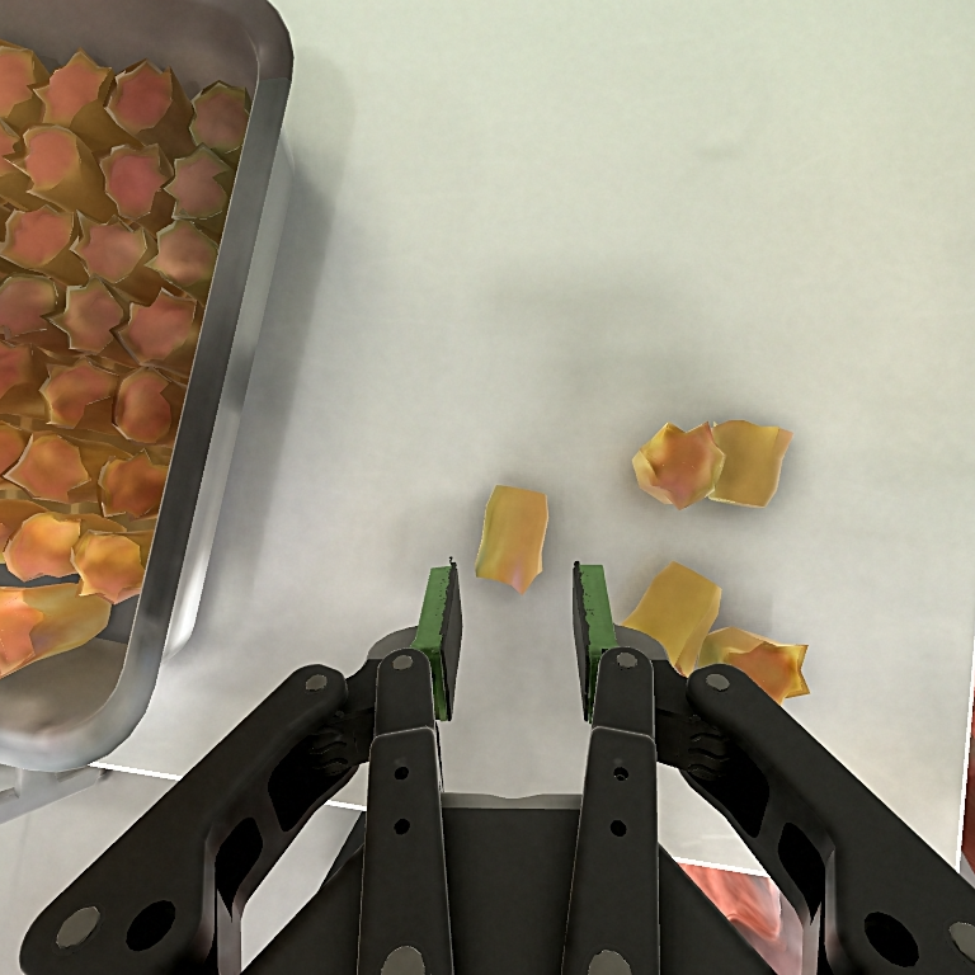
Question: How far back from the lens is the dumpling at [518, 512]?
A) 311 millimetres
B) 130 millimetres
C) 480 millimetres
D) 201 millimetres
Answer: D

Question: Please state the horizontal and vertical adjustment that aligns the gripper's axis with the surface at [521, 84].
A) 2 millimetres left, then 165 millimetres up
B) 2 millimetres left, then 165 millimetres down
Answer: A

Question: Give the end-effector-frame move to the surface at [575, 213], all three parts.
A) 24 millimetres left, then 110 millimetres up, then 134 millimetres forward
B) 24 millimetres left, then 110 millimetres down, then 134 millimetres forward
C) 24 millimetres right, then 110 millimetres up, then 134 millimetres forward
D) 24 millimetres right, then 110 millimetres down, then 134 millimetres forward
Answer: C

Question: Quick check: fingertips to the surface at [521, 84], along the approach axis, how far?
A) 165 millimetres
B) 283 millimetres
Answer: A

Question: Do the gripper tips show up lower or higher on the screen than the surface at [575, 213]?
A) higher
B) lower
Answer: B

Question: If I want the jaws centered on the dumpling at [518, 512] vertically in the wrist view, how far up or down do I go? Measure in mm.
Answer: 3 millimetres up

